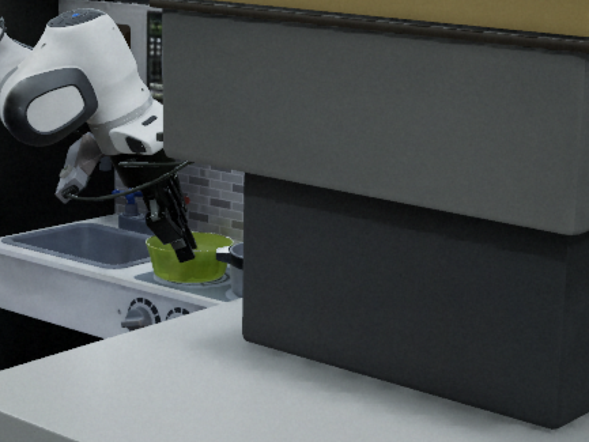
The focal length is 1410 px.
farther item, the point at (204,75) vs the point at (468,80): the point at (204,75)
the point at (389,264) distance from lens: 0.885 meters
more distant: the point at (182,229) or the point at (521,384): the point at (182,229)
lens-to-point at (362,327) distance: 0.907 meters
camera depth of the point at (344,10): 0.839 meters
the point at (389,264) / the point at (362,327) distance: 0.049 meters
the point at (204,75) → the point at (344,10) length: 0.126 meters
